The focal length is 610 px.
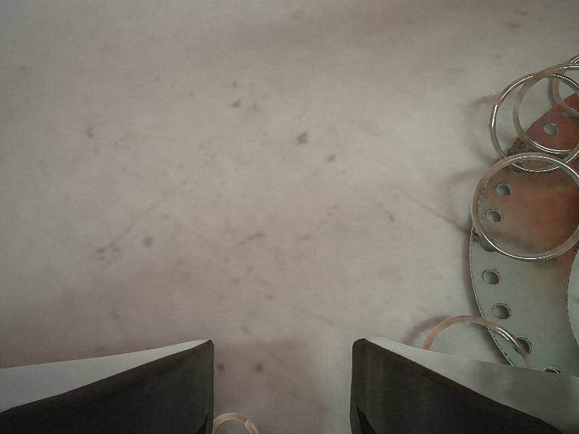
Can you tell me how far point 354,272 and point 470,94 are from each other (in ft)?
0.206

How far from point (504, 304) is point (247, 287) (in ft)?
0.181

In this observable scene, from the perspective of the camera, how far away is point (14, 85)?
0.163 m

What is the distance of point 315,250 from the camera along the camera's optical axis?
5.49 inches

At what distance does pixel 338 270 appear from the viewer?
137 millimetres

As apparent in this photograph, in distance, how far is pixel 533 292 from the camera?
0.132m

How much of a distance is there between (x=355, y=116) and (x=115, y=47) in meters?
0.070

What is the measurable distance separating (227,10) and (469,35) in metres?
0.070

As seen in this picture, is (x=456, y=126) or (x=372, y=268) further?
(x=456, y=126)

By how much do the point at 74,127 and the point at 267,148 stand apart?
1.95 inches

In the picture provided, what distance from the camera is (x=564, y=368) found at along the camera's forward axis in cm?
12.3

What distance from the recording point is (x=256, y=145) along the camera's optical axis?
0.506 feet

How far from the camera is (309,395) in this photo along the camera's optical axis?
4.84 inches

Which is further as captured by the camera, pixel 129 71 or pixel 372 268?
pixel 129 71

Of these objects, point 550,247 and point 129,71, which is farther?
point 129,71

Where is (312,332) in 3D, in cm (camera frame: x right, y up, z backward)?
(0.5, -2.4, -13.0)

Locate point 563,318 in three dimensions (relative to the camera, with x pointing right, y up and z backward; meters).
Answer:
(0.057, -0.021, -0.128)

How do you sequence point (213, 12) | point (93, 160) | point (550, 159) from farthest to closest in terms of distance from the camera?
point (213, 12)
point (93, 160)
point (550, 159)

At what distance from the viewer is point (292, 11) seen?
17.9 centimetres

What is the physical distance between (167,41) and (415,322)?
0.337 feet

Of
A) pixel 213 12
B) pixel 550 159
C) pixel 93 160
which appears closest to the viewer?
pixel 550 159

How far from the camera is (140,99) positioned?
0.161 meters

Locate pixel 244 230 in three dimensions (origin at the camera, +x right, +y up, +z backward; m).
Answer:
(-0.010, -0.003, -0.142)
